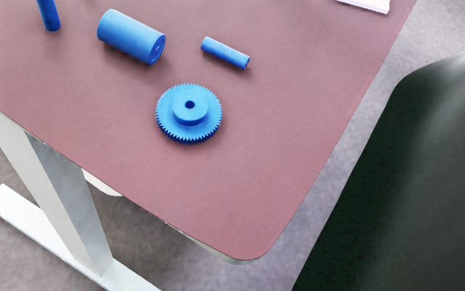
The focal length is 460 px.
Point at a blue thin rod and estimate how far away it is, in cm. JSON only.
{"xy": [228, 57], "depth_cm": 46.6}
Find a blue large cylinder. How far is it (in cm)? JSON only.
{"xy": [131, 44], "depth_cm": 43.9}
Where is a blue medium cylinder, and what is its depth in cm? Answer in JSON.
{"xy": [50, 23], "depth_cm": 45.3}
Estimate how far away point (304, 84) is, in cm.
48.0
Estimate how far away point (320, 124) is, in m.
0.460
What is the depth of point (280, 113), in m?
0.459
